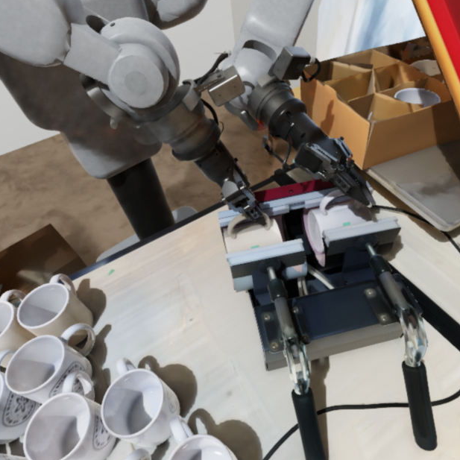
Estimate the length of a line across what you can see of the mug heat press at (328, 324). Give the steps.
Real size ≈ 23.8 cm
Edges: (259, 343), (417, 302)
Size in the image = √((417 − 259)² + (343 − 302)²) = 163 px
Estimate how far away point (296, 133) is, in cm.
47.4
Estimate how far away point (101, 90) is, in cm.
34.2
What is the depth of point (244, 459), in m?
0.452
